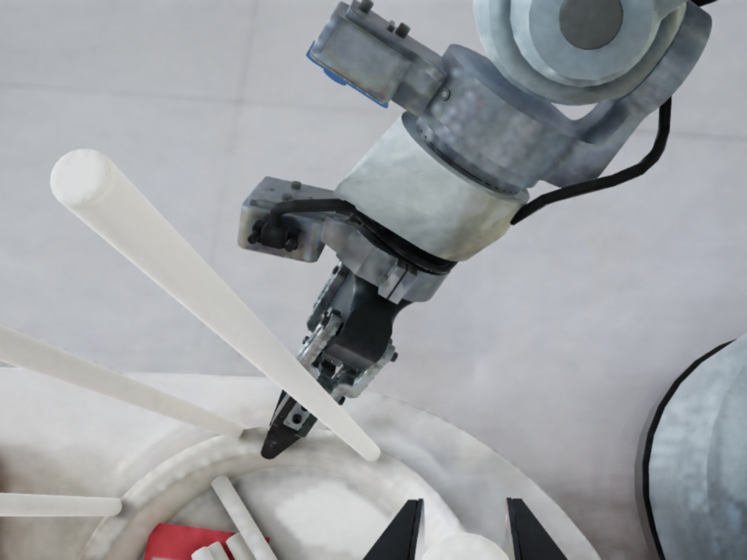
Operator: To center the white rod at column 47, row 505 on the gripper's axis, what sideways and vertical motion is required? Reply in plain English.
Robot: The in-plane displacement from the gripper axis to the white rod at column 47, row 505 amounts to 19.6 centimetres left and 15.3 centimetres down.
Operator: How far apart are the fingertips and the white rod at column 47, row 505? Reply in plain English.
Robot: Distance from the claw tips to the white rod at column 47, row 505 is estimated at 35.8 centimetres.
